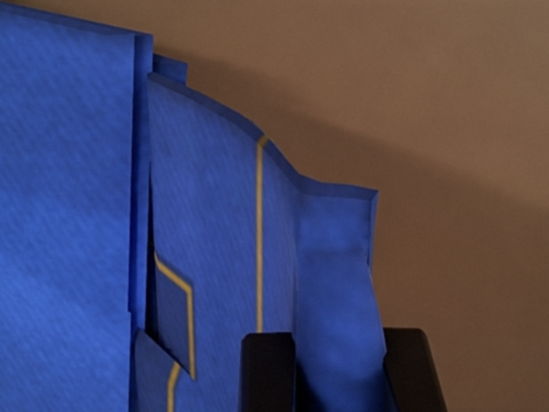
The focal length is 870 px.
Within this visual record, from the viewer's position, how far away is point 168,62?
19.9cm

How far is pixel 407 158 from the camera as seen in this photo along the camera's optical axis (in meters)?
0.27

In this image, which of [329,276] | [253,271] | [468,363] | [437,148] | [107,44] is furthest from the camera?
[468,363]

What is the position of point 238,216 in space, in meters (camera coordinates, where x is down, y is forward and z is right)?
(0.002, 0.170, -0.007)

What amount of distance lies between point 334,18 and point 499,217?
0.278 ft

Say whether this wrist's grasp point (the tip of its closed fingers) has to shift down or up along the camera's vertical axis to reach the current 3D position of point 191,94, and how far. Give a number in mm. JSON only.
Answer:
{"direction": "up", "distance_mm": 51}

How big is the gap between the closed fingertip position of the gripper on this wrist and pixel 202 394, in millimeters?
77

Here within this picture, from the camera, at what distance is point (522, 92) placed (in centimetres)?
26.1

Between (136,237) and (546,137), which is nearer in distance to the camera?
(136,237)

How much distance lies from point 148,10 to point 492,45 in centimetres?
9.9

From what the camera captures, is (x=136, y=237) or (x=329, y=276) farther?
(x=136, y=237)

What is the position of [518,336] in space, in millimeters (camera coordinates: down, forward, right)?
(44, 298, 83)

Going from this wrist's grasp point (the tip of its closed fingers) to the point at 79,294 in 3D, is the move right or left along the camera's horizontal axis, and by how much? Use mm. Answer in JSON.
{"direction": "left", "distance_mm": 59}

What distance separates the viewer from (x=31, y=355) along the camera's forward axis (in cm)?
24.0

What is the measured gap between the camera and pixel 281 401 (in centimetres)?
11.4

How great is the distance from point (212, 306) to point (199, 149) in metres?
0.04

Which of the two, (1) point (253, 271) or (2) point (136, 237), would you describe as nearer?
(1) point (253, 271)

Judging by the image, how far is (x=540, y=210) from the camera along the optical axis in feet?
0.91

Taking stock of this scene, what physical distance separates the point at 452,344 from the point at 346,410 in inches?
7.37

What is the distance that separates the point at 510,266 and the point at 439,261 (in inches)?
0.94

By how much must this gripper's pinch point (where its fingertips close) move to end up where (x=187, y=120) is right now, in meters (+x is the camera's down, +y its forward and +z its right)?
(-0.046, 0.048, -0.027)

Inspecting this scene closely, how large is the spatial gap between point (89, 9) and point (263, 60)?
0.167 feet

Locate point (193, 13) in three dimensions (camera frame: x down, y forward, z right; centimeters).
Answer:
(-5.4, 24.5, -2.3)

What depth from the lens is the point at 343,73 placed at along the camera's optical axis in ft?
0.84

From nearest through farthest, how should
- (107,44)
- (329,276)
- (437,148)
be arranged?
(329,276)
(107,44)
(437,148)

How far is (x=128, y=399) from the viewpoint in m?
0.23

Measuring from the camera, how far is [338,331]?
0.393 ft
